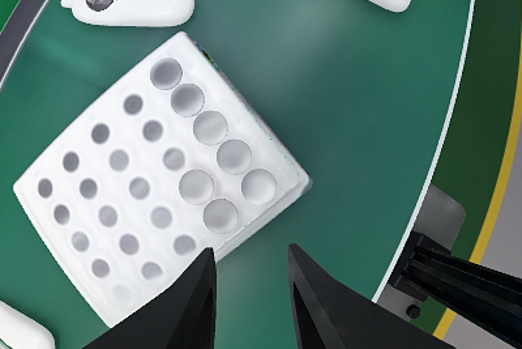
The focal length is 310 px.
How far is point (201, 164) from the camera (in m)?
0.172
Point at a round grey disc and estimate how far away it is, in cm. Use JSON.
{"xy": [221, 209], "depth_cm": 16.9}
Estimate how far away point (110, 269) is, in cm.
16.7
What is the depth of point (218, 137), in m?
0.171
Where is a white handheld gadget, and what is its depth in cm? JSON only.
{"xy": [166, 0], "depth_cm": 19.0}
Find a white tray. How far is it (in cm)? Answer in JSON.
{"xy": [128, 182], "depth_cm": 17.0}
